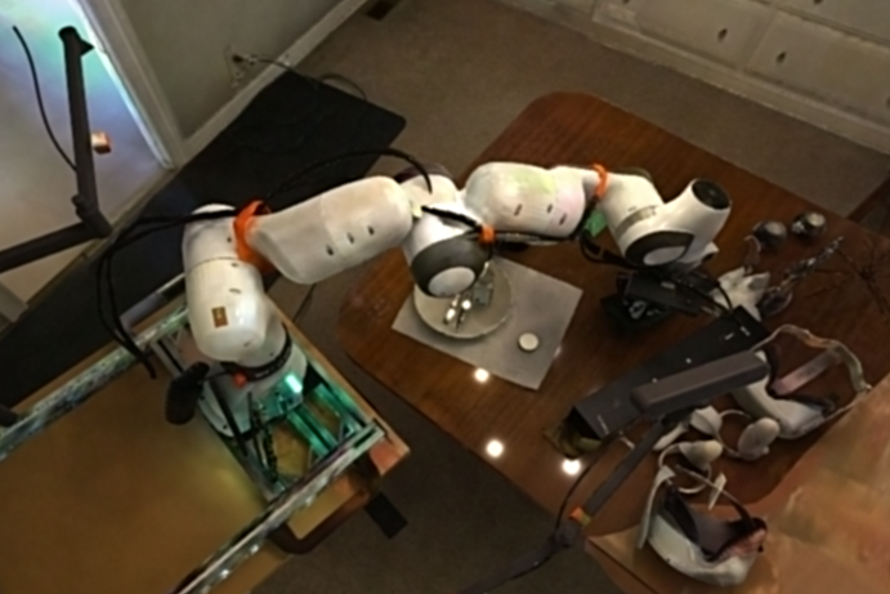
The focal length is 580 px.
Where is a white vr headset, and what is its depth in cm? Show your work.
Position in the image: (733, 540)
Opposite edges: (688, 574), (722, 473)
Span in pixels = √((722 - 688)² + (574 - 473)²) = 107 px
Actual span ≈ 18.6 cm
Distance = focal length · actual span / span in pixels = 580 · 18.6 / 107 = 100.8 cm
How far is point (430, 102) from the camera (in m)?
2.728
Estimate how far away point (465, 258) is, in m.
0.800
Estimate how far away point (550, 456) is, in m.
1.167
